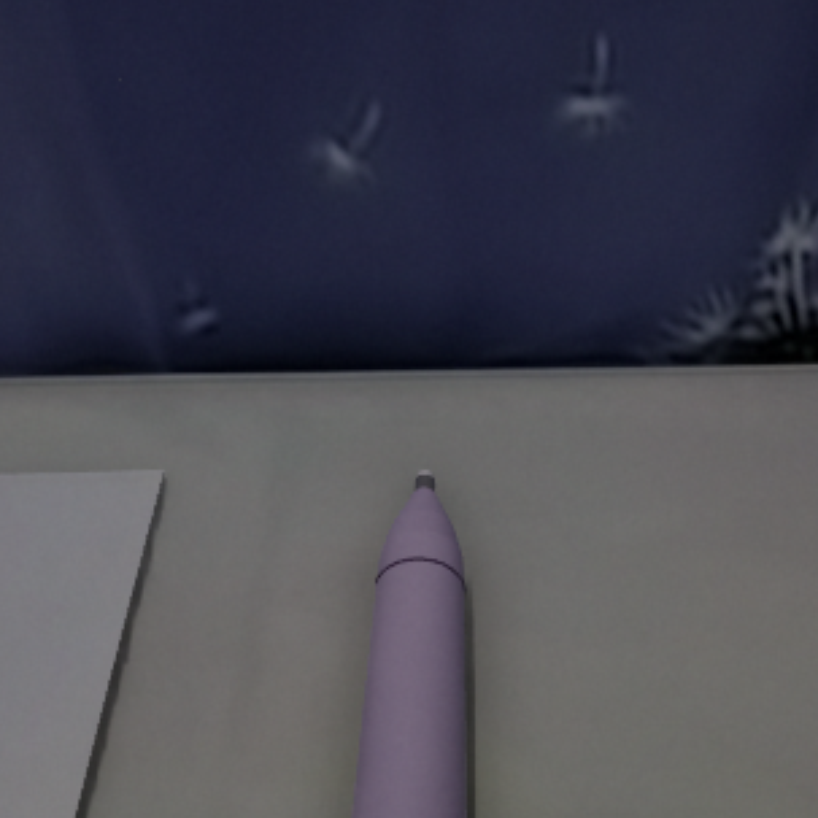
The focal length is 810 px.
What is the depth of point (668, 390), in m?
0.291
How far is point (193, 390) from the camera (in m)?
0.286
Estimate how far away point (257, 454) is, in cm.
25.7
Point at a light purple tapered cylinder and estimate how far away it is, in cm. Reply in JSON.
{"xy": [417, 811], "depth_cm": 14.1}
